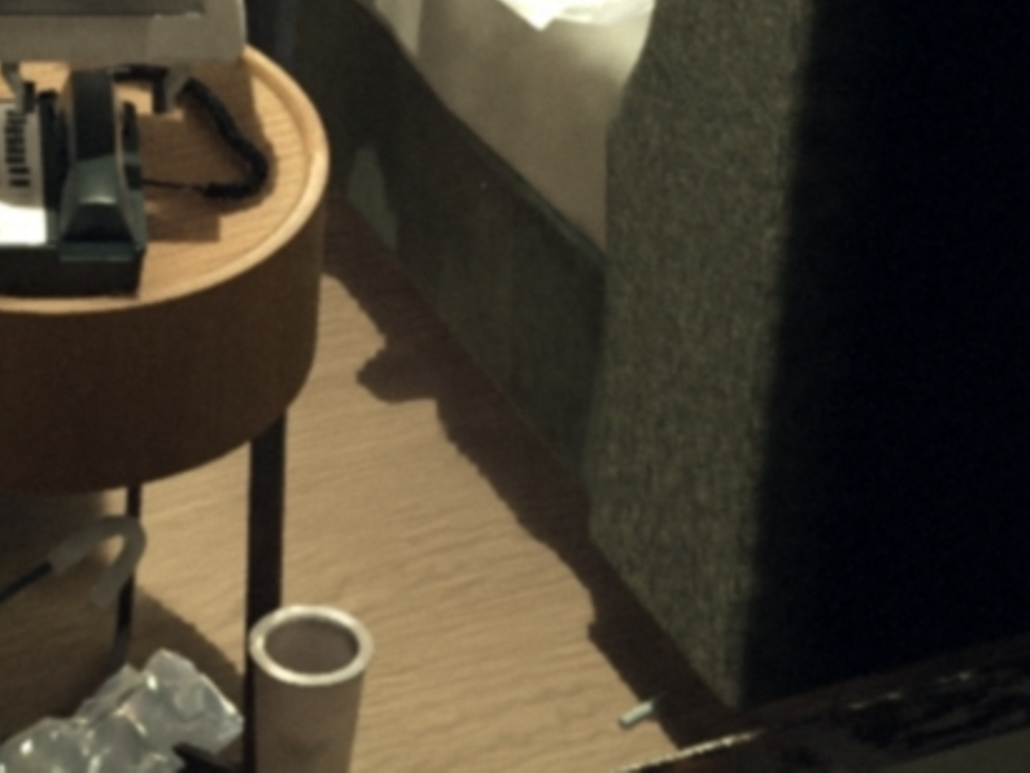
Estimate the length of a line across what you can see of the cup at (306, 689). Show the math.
Real size ≈ 7.6 cm
Edges: (255, 689), (362, 689)
Apparent size = 362 − 255 = 107 px
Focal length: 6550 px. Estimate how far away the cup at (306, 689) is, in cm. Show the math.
Depth = focal length × real size / apparent size = 6550 × 7.6 / 107 = 465.2 cm
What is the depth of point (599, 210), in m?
4.889
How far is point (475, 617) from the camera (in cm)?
502.2
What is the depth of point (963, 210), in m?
4.622
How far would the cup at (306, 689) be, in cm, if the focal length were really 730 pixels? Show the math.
Depth = focal length × real size / apparent size = 730 × 7.6 / 107 = 51.9 cm
